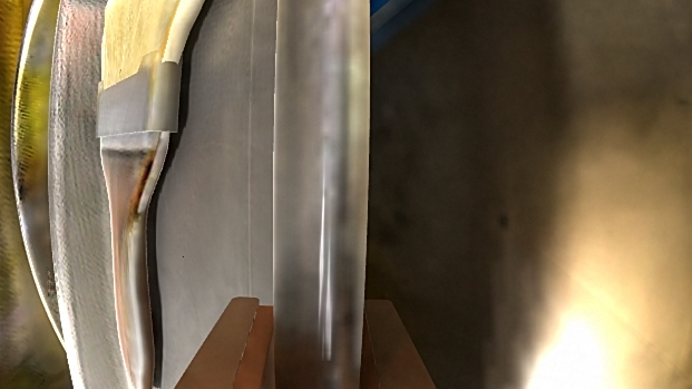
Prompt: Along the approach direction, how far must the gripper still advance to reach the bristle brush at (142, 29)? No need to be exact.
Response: 3in

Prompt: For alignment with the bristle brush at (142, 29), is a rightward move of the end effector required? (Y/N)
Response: N

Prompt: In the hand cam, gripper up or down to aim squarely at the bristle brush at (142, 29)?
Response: Up

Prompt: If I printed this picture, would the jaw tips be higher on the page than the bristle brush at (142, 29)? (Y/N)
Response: N

